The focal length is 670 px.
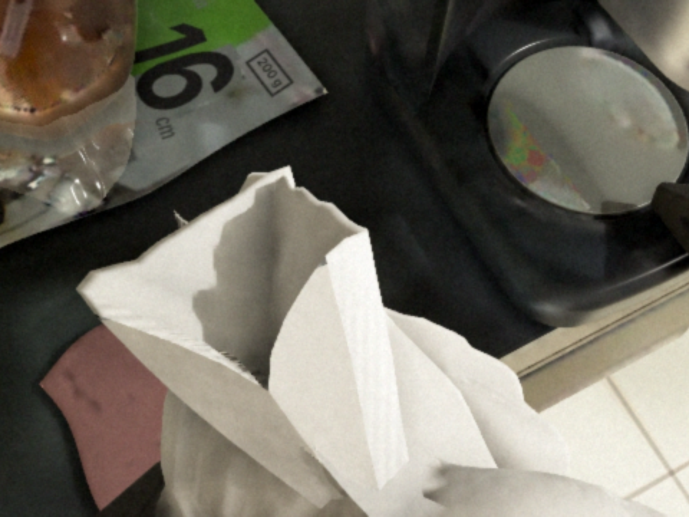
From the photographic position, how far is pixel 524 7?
13.94 inches

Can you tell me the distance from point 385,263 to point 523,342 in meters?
0.08

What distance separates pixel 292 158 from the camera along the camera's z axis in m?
0.36

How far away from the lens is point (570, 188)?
1.031 ft

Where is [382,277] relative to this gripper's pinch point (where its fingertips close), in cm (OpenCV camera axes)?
(2.2, -2.7, 22.1)

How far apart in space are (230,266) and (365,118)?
30.9 centimetres

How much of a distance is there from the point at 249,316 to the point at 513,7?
0.33 meters

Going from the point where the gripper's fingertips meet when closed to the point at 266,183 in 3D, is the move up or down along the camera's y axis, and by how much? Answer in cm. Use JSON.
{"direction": "up", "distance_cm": 4.6}

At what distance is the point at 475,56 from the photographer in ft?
1.12

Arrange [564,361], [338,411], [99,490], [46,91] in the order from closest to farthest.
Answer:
[338,411]
[99,490]
[46,91]
[564,361]

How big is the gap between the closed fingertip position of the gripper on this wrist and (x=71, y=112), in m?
0.27

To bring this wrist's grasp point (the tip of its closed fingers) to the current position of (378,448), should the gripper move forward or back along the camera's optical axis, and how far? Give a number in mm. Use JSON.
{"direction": "back", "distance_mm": 53}

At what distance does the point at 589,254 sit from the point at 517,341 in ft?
0.17

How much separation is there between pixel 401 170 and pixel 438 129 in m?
0.04

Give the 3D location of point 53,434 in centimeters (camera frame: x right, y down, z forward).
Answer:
(-13.1, 7.9, 30.0)

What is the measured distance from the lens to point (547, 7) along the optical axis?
35.4cm

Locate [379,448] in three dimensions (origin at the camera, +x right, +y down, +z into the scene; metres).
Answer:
(0.003, 0.016, 0.057)

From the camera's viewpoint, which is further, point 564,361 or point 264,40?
point 564,361

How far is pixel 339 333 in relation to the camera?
0.170 feet

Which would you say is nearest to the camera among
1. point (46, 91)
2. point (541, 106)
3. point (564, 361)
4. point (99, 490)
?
point (99, 490)

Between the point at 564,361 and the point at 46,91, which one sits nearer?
the point at 46,91

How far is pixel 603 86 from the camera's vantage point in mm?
337

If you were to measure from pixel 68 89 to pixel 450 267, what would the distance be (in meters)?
0.20

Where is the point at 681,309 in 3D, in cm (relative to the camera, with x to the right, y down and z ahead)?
(33.2, 5.0, 67.1)

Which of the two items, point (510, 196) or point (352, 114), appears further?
point (352, 114)

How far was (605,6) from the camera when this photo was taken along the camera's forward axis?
179 millimetres

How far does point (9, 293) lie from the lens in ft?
1.07
